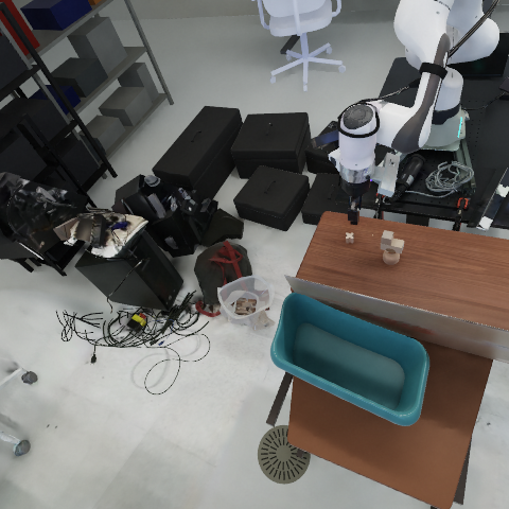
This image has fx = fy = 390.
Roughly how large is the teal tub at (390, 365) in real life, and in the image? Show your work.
Real size ≈ 40.8 cm
Edge pixels: (276, 330), (425, 389)
Apparent size = √((425 - 276)² + (389 - 330)²) = 160 px
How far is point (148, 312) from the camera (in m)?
2.224
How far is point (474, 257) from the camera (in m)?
1.148
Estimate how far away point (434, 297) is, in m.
1.101
